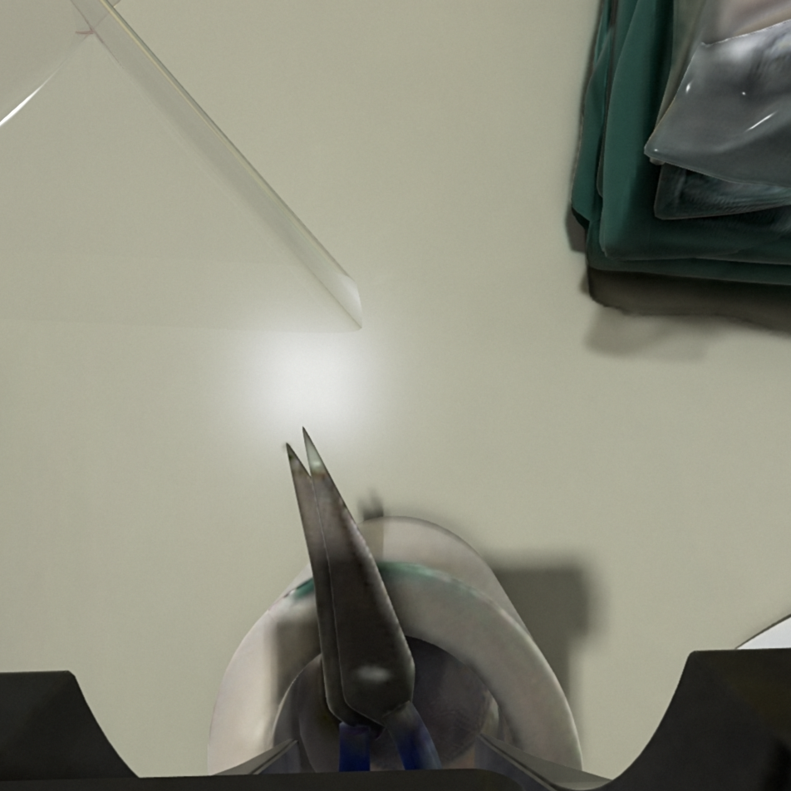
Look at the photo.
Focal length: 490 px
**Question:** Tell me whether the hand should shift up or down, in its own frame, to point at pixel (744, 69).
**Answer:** Up

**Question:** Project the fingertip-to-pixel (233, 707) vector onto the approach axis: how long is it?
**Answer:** 1.2 cm

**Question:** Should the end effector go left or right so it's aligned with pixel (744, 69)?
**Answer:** Right

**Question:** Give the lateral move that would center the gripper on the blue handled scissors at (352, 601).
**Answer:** Left: 1.0 cm

